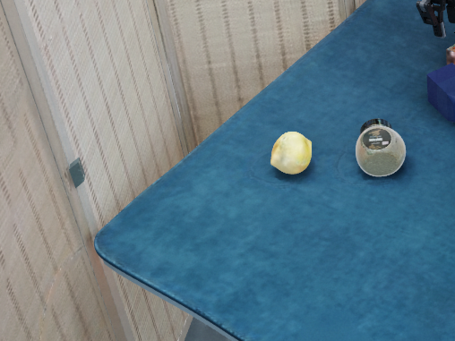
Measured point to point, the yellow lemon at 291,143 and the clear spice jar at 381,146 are 0.16 m apart.
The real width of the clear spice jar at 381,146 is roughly 0.09 m.
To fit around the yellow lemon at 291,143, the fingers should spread 0.07 m.
